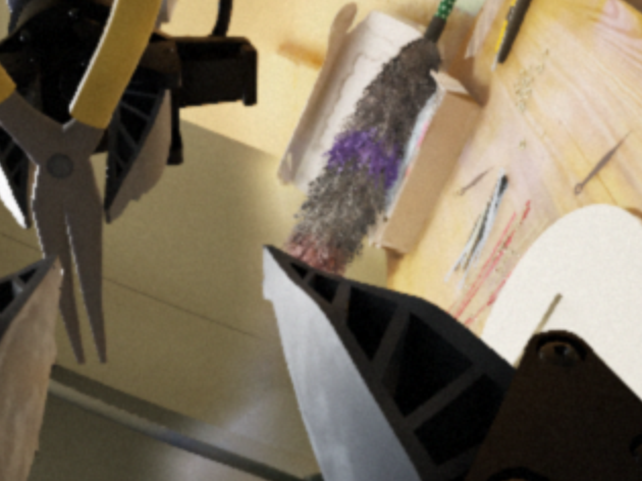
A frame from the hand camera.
Can you tell if the feather duster at (x=365, y=164) is closer to the camera than the spot at pixel (x=565, y=300)?
No.
Can you tell if the yellow handled pliers at (x=60, y=190) is closer to the camera than the spot at pixel (x=321, y=404)?
No.
Can you tell if the spot at pixel (x=221, y=3) is closer to the camera than the utility knife at (x=504, y=49)?
Yes.
